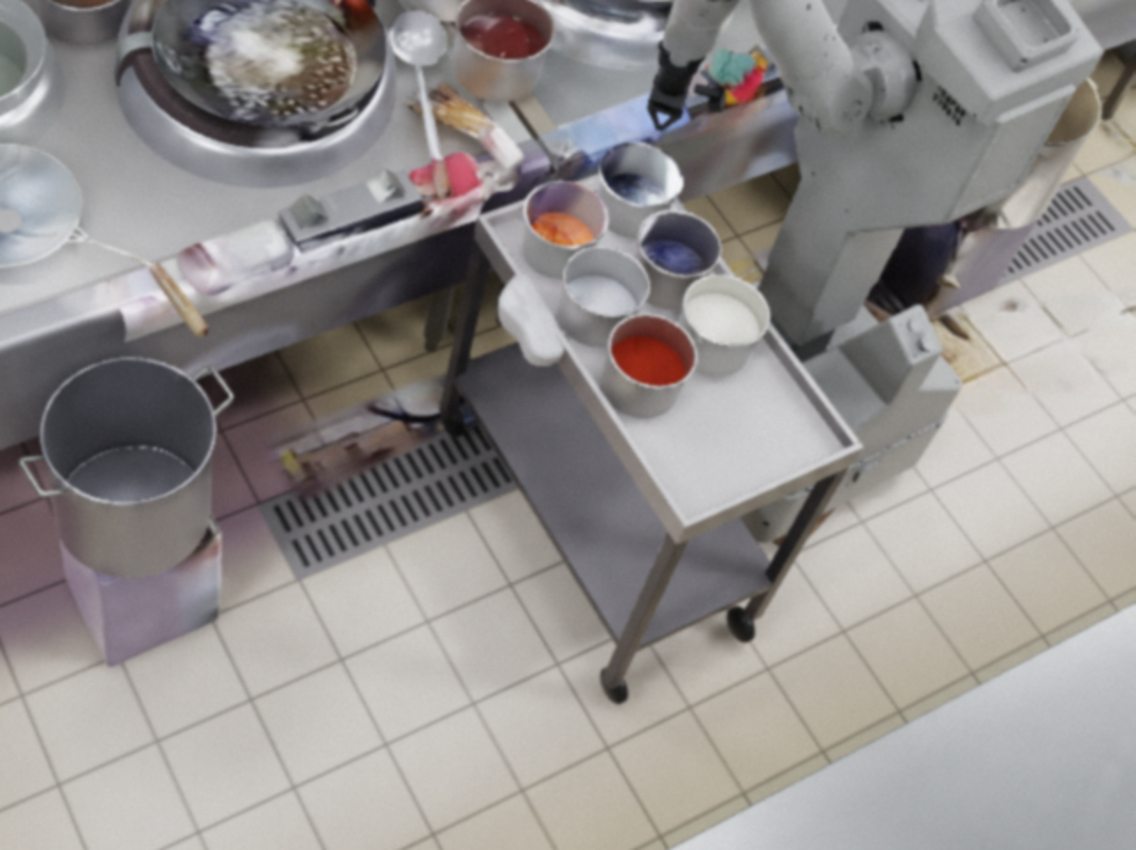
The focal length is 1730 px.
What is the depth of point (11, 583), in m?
3.57
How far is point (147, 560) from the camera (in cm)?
316.6
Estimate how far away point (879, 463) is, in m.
3.73
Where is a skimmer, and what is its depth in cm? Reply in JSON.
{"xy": [2, 183], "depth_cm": 324.0}
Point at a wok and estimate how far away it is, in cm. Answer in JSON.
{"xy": [342, 36], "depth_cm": 343.7}
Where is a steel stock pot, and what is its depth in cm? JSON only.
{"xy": [118, 491], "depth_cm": 331.9}
